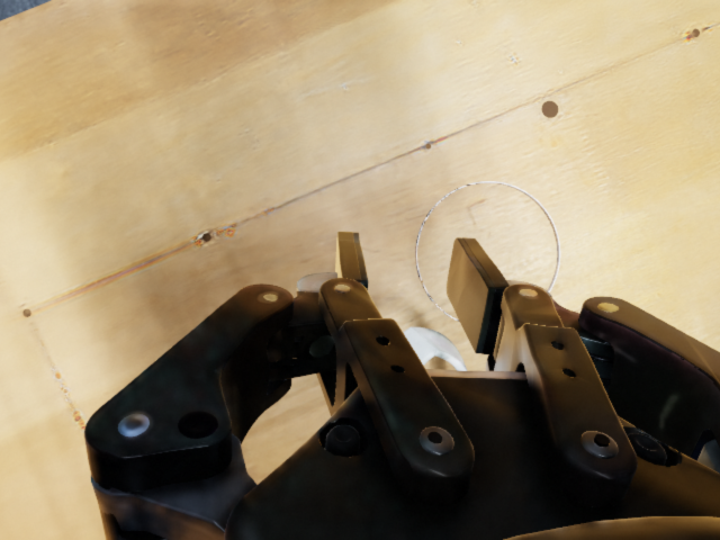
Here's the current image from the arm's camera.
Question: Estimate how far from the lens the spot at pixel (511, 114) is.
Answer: about 282mm

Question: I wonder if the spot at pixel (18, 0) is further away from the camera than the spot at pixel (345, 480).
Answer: yes

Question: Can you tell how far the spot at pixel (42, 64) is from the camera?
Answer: about 259mm

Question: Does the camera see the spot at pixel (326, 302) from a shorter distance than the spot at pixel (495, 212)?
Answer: yes

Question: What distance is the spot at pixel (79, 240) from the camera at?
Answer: about 263mm

